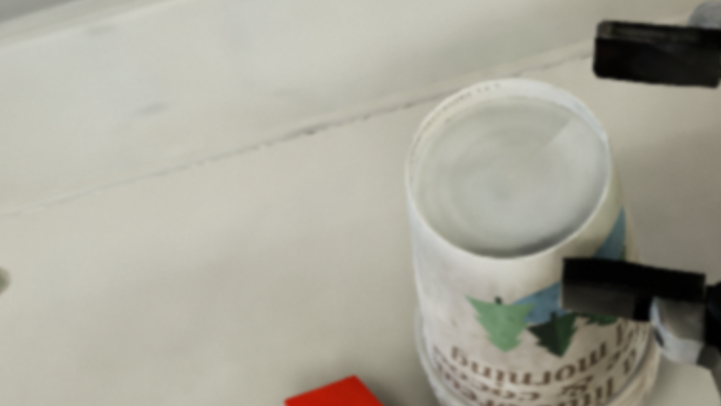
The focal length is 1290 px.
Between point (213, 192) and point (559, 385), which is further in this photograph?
point (213, 192)

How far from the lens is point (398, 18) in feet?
1.710

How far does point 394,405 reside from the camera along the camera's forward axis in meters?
0.501

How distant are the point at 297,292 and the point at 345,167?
60mm

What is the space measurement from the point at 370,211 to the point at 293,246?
35 mm

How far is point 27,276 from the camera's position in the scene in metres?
0.561

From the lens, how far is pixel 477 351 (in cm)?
41.3

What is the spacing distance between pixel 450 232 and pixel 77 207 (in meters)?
0.245

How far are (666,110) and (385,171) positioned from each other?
0.120 meters

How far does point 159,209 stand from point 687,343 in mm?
290

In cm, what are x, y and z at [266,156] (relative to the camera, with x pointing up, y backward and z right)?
(2.1, -56.5, -4.1)

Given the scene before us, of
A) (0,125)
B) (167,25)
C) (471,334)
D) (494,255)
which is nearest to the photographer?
(494,255)

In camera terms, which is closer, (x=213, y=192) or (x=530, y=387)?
(x=530, y=387)

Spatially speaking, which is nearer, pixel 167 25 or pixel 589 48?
pixel 167 25

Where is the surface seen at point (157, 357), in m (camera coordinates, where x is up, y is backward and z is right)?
(-0.063, -0.530, -0.084)

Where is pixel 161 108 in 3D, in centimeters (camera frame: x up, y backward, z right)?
(4.0, -54.2, -8.4)

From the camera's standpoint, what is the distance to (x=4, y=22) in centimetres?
49.0

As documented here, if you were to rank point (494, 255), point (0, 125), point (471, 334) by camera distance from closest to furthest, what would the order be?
1. point (494, 255)
2. point (471, 334)
3. point (0, 125)

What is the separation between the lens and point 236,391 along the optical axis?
0.516 metres

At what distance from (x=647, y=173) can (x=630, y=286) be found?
0.646 ft

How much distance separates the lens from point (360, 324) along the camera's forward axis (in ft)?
1.704

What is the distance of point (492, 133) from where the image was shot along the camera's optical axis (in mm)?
392

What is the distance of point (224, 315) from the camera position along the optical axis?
533 millimetres
